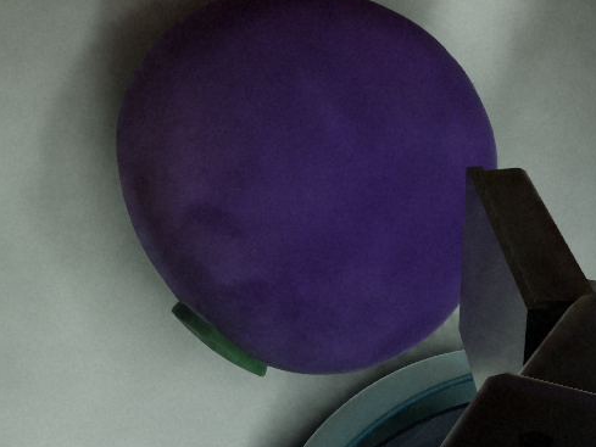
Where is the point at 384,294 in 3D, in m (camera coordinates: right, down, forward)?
(0.016, 0.013, 0.247)

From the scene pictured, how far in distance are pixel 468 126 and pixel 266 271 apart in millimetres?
48

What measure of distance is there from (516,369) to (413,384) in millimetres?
164

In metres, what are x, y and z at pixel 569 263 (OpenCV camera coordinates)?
(0.026, 0.004, 0.130)

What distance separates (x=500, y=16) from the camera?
30.4 centimetres

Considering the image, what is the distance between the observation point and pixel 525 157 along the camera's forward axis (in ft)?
1.017

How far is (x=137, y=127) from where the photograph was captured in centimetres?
24.7

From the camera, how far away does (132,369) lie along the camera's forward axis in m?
0.300

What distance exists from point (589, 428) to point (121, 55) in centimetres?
21.4

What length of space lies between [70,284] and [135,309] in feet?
0.052

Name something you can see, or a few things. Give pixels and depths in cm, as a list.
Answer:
- purple plush toy (368, 124): 23.9 cm

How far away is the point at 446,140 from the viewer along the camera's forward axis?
247 millimetres

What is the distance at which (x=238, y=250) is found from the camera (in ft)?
0.789

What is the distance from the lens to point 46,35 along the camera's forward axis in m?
0.286

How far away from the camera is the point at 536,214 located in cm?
14.1
